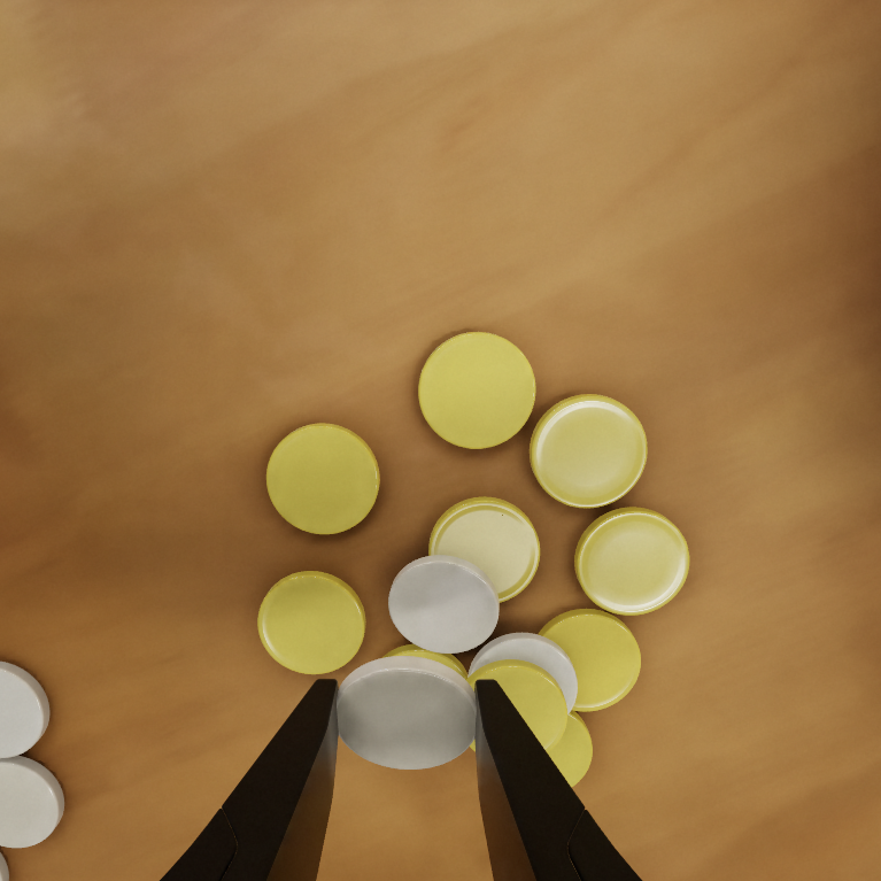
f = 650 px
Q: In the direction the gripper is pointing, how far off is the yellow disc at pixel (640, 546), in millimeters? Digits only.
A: 41
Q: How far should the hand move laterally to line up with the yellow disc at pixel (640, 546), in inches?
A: 2.3 to the right
